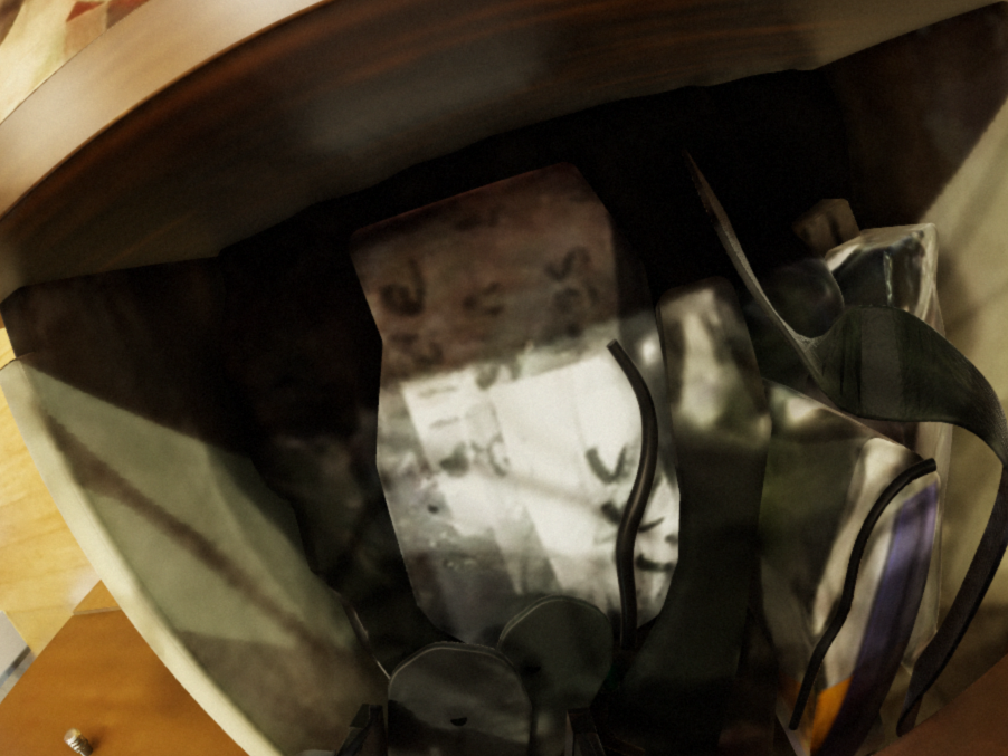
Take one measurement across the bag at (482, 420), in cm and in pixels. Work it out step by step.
Real size ≈ 9.2 cm
Edges: (377, 435), (667, 396)
Apparent size = √((667 − 377)² + (435 − 396)²) = 293 px
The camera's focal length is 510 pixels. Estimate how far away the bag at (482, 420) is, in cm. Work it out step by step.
Depth = focal length × real size / apparent size = 510 × 9.2 / 293 = 16.0 cm
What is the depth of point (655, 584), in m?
0.164
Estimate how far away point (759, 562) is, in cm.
15.2
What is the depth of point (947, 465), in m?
0.144
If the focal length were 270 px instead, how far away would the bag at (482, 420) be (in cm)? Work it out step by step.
Depth = focal length × real size / apparent size = 270 × 9.2 / 293 = 8.5 cm
